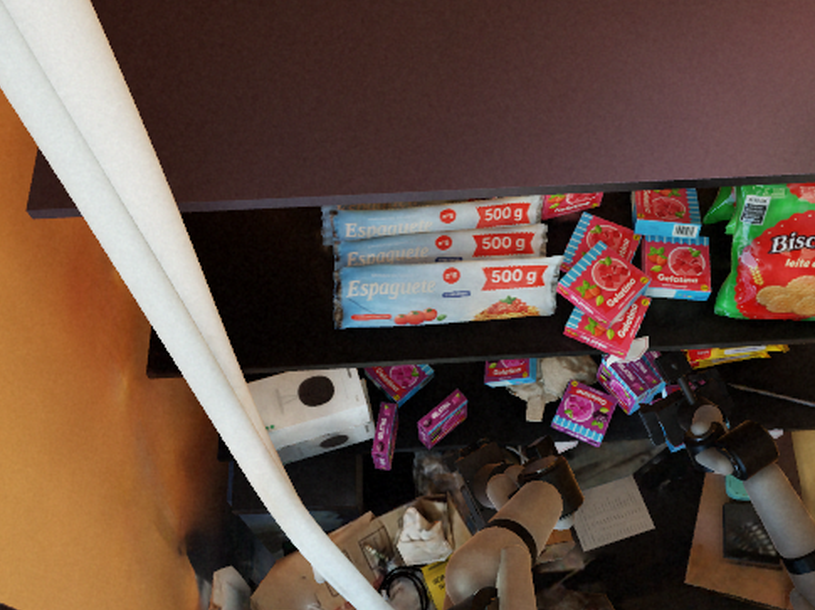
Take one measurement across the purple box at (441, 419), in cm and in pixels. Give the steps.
Real size: about 10.7 cm
Edges: (420, 438), (467, 398)
Size in pixels = sqrt((467 - 420)^2 + (438 - 398)^2) = 62 px
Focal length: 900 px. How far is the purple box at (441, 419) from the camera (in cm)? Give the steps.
Distance = focal length * real size / size in pixels = 900 * 10.7 / 62 = 155.3 cm
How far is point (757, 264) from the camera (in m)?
1.14
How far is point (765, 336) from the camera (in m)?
1.21
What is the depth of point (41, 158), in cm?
88.6
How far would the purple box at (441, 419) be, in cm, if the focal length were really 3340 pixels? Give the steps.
Distance = focal length * real size / size in pixels = 3340 * 10.7 / 62 = 576.4 cm
